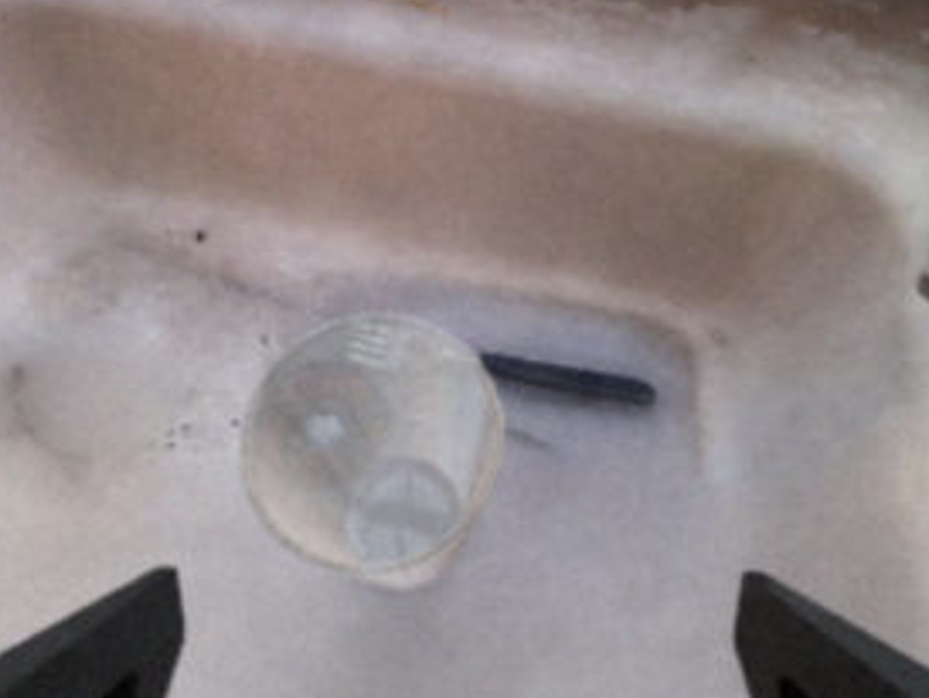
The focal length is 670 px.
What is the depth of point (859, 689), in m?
0.076
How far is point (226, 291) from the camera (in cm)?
34.8
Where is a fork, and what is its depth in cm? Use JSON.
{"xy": [559, 379], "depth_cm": 31.8}
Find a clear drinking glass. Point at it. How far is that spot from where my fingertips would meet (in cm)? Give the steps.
Where the fingertips would meet: at (460, 600), depth ≈ 10.8 cm
Clear drinking glass: at (362, 403), depth ≈ 23.5 cm
Forward = object depth − fingertip depth = 23.5 − 10.8 = 12.7 cm
Right of the fingertips ≈ -3.6 cm
Down from the fingertips ≈ -0.8 cm
Total distance = √(forward² + right² + down²) = √(12.7² + (-3.6)² + (-0.8)²) = 13.2 cm
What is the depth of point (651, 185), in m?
0.322
